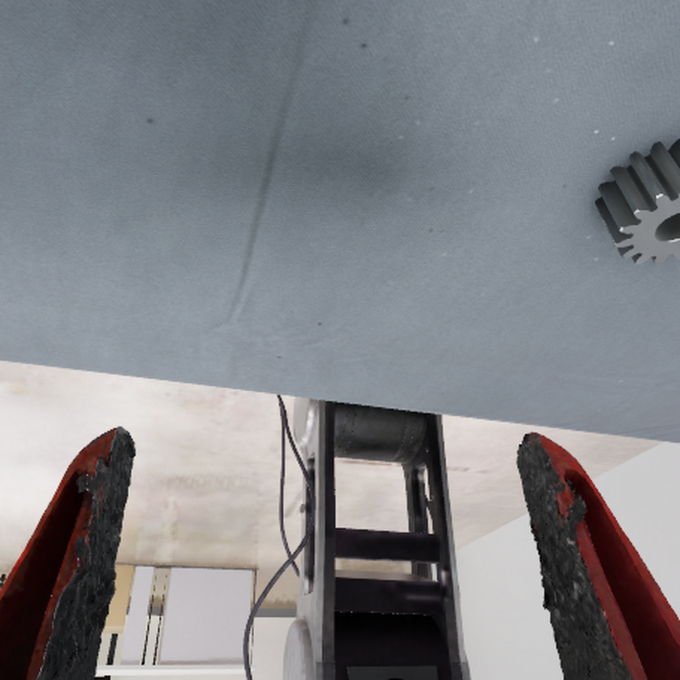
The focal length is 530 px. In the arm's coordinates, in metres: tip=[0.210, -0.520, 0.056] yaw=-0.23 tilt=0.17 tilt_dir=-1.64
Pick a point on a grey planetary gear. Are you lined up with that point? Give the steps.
Grey planetary gear: at (661, 188)
Going straight down, the gripper lands at: (317, 128)
Offset right in the picture ≈ 0.122 m
Offset up in the picture ≈ -0.013 m
Picture right, in the arm's axes = (cos(yaw), sin(yaw)) = (cos(-0.23), sin(-0.23)) = (0.974, -0.228)
Picture up, in the arm's axes = (-sin(yaw), cos(yaw)) = (0.228, 0.974)
Move = offset right × picture right + offset up × picture up = 0.122 × (0.974, -0.228) + (-0.013) × (0.228, 0.974) = (0.116, -0.040) m
Target = tip + move = (0.210, -0.520) + (0.116, -0.040) = (0.326, -0.560) m
Distance to move = √(0.116² + (-0.040)²) = 0.123 m
Lined up (within 0.02 m)? 0.123 ≥ 0.02, so no
